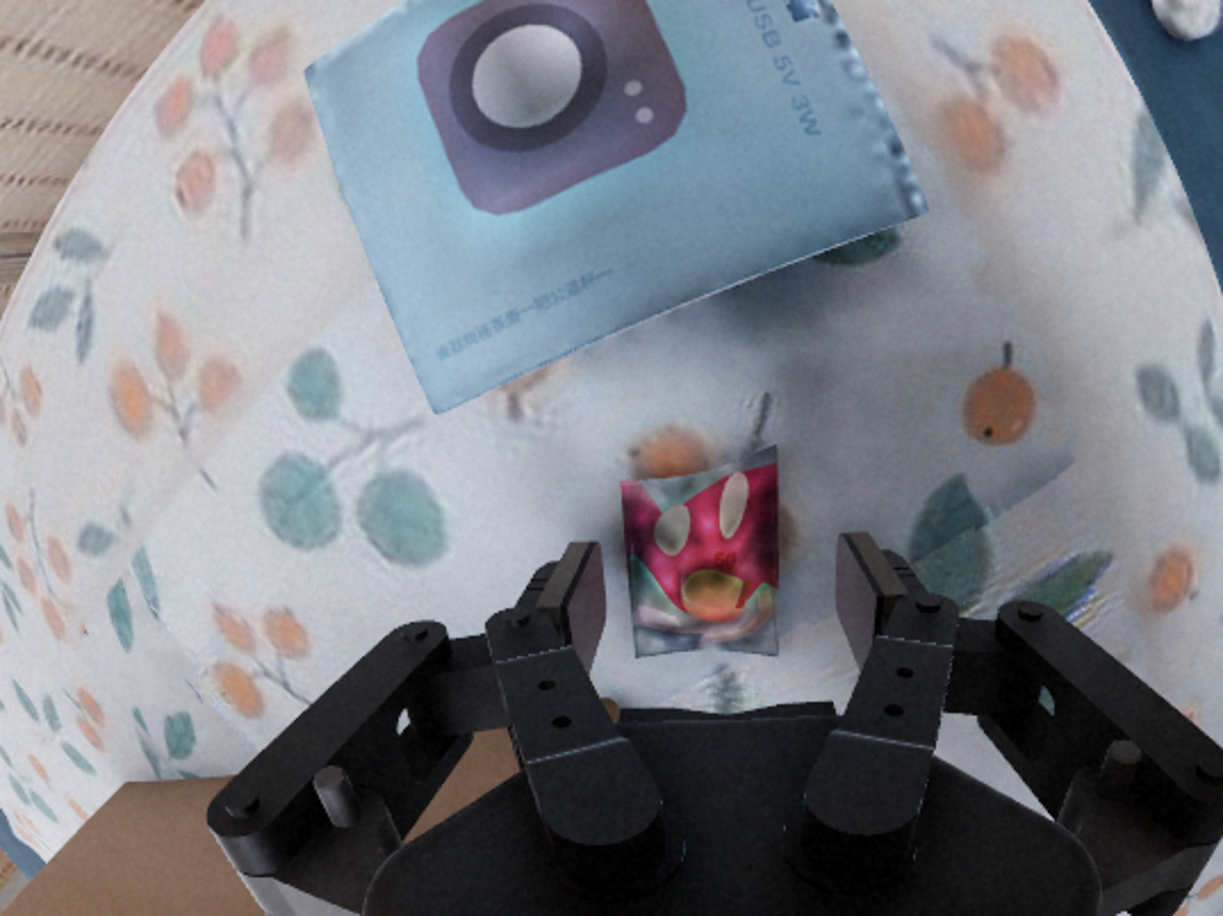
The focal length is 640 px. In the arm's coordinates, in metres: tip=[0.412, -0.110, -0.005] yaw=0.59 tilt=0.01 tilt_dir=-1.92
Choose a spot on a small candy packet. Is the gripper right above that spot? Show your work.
Small candy packet: at (693, 568)
Going straight down, the gripper lands at: (719, 552)
Offset right in the image ≈ -0.007 m
Offset up in the image ≈ -0.004 m
Image right, in the arm's axes = (cos(yaw), sin(yaw)) = (cos(0.59), sin(0.59)) = (0.831, 0.556)
Image up, in the arm's axes = (-sin(yaw), cos(yaw)) = (-0.556, 0.831)
Move = offset right × image right + offset up × image up = -0.007 × (0.831, 0.556) + (-0.004) × (-0.556, 0.831) = (-0.004, -0.007) m
New position = tip + move = (0.412, -0.110) + (-0.004, -0.007) = (0.408, -0.117) m
Length of the move = √((-0.004)² + (-0.007)²) = 0.008 m
Lined up (within 0.02 m)? 0.008 < 0.02, so yes
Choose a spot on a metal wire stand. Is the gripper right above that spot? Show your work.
Metal wire stand: at (1196, 14)
Going straight down, the gripper lands at: (719, 552)
Offset right in the image ≈ 0.146 m
Offset up in the image ≈ 0.161 m
Image right, in the arm's axes = (cos(yaw), sin(yaw)) = (cos(0.59), sin(0.59)) = (0.831, 0.556)
Image up, in the arm's axes = (-sin(yaw), cos(yaw)) = (-0.556, 0.831)
Move = offset right × image right + offset up × image up = 0.146 × (0.831, 0.556) + 0.161 × (-0.556, 0.831) = (0.032, 0.215) m
New position = tip + move = (0.412, -0.110) + (0.032, 0.215) = (0.444, 0.105) m
Length of the move = √(0.032² + 0.215²) = 0.217 m
Lined up (within 0.02 m)? 0.217 ≥ 0.02, so no
